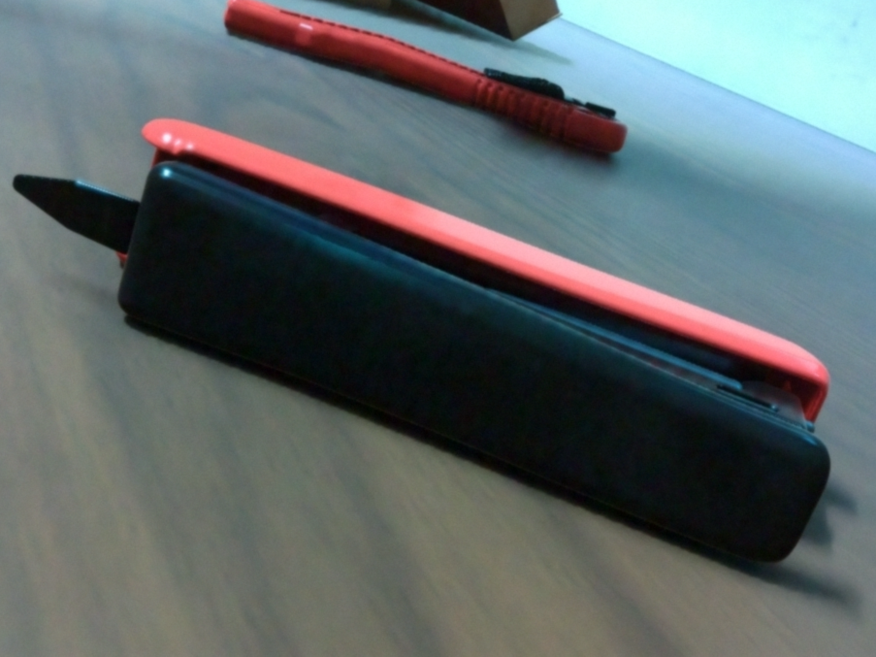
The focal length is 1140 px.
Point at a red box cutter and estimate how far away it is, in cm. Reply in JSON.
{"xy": [438, 73], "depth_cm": 40.3}
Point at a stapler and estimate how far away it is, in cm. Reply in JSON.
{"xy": [588, 421], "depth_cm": 13.6}
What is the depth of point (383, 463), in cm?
13.4
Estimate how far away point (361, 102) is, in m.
0.353
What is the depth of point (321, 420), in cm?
13.9
